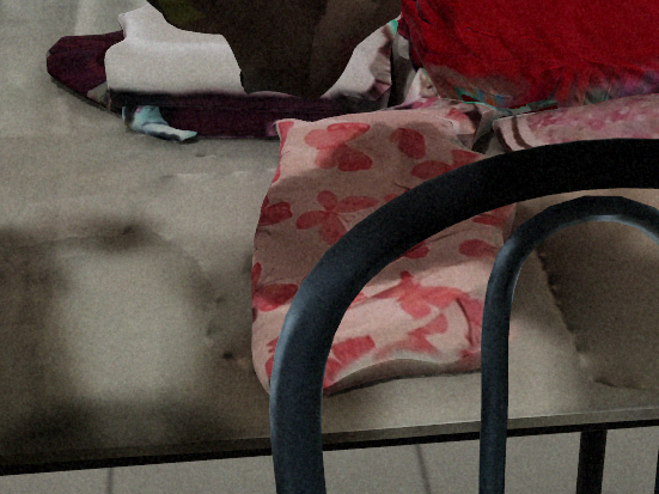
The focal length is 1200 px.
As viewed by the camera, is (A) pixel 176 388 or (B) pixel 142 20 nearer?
(A) pixel 176 388

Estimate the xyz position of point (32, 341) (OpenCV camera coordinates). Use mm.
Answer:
(-197, 63, 806)

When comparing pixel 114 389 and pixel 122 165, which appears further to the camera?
pixel 122 165

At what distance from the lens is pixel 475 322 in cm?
74.9

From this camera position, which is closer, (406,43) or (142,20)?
(142,20)

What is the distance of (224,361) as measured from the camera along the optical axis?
30.60 inches

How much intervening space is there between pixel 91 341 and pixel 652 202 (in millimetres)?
424

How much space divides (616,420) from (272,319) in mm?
223

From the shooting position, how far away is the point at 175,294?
0.84 meters

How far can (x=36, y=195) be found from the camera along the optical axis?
37.80 inches

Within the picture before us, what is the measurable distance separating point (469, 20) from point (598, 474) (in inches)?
34.68

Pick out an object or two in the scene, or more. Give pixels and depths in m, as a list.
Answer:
- black chair (339, 274): 0.593 m

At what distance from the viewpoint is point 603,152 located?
1.920ft

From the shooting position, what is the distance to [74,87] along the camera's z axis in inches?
42.74

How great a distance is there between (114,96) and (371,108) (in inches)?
8.79

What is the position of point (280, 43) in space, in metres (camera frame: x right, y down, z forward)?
(-0.026, -0.110, 0.651)

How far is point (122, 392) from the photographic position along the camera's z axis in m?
0.76

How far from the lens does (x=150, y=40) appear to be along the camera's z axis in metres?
1.03
